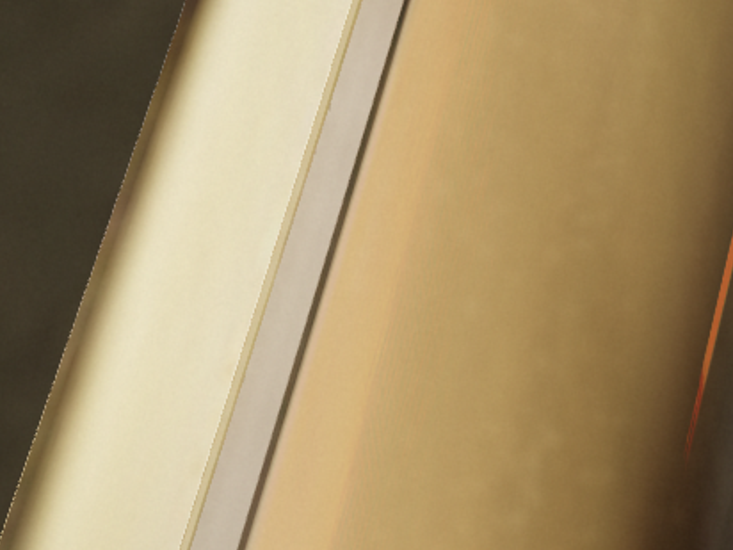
(1) What is the depth value of point (24, 299)? Measure in metres. Just the number.
Solution: 2.53
(2) Does the gap between the lens and point (66, 61) exceed 4.3 meters? Write 1 for yes and 0 for no.
Solution: 0
(3) Range to point (141, 75)? Measure in metres. Just the number.
Solution: 2.63
(4) Find the distance between point (9, 136) and the camera. Measure in metres. Just the number.
Solution: 2.61
(5) I'd like to know the distance between point (24, 299) and point (141, 75). Measure in metres. Just the number.
Solution: 0.14
